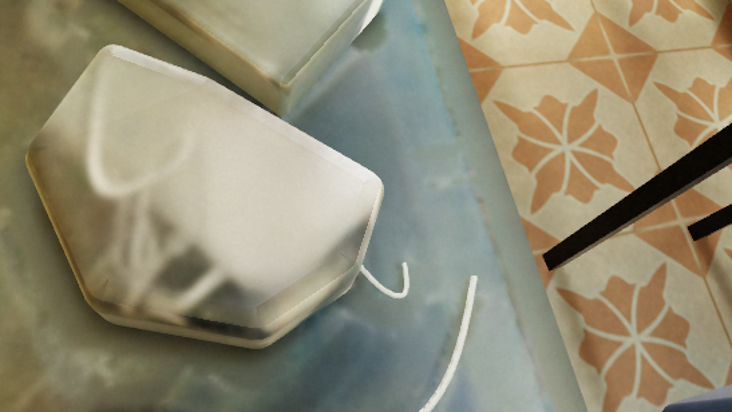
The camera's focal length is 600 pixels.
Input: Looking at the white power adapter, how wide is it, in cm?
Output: 17
